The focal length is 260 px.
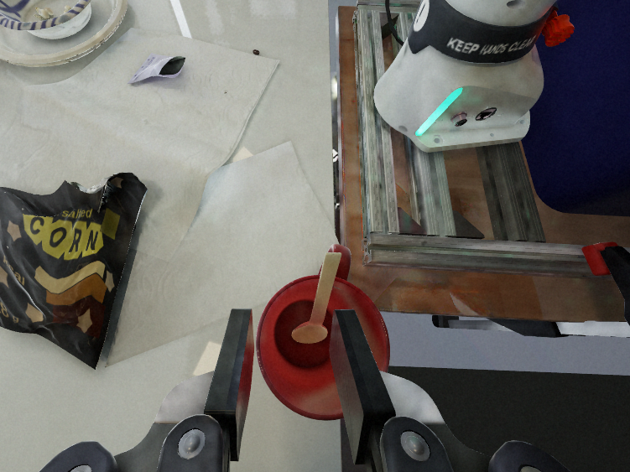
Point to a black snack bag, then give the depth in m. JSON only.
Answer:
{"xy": [59, 294], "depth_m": 0.211}

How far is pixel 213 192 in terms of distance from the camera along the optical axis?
307 millimetres

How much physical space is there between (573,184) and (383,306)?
30.6cm

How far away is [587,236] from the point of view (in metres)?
0.44

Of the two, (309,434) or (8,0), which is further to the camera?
(8,0)

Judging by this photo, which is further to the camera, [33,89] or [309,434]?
[33,89]

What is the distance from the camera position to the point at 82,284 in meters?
0.22

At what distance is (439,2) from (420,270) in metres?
0.30

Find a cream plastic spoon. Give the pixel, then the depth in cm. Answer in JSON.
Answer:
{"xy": [324, 289], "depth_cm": 18.7}

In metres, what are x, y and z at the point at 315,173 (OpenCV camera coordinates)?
(-0.006, -0.082, 0.338)

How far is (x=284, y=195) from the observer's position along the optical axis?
12.59 inches

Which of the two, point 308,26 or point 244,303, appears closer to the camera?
point 244,303

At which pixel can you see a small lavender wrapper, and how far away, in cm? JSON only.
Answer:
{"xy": [149, 69], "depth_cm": 33.2}

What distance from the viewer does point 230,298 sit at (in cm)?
27.3

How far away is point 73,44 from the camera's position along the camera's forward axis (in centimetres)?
33.9

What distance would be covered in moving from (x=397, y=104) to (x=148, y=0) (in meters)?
0.45

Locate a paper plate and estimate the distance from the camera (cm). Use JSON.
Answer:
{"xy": [52, 64], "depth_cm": 31.1}

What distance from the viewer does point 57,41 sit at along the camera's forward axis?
33.7cm

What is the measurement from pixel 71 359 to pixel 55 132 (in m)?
0.28

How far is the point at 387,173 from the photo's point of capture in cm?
38.3

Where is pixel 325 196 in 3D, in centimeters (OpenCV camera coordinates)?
(0.7, -5.0, 32.9)
